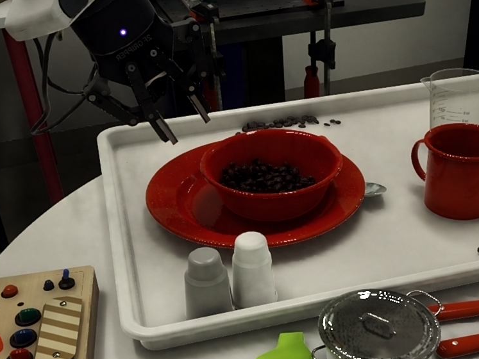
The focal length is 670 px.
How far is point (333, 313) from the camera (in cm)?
57.0
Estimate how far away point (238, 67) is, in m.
2.366
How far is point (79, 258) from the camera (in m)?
0.727
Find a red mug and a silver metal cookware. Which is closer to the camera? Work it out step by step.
Red mug: pixel (465, 161), depth ≈ 70.7 cm
Silver metal cookware: pixel (381, 322), depth ≈ 55.9 cm
Depths: 55.9 < 70.7
Closer: silver metal cookware
